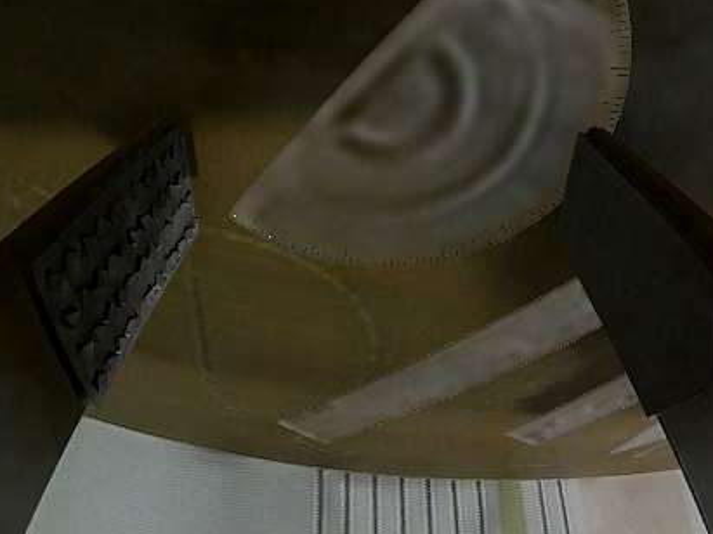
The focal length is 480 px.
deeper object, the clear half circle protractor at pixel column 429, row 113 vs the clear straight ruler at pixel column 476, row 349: clear straight ruler
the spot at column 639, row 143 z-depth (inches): 3.9
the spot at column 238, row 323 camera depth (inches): 6.1
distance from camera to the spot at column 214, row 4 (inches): 3.2
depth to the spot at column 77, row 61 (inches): 3.6
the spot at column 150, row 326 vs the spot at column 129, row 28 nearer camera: spot at column 129, row 28
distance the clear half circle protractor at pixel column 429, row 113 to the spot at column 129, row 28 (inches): 2.6
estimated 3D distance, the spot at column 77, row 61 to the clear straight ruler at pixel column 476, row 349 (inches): 5.6
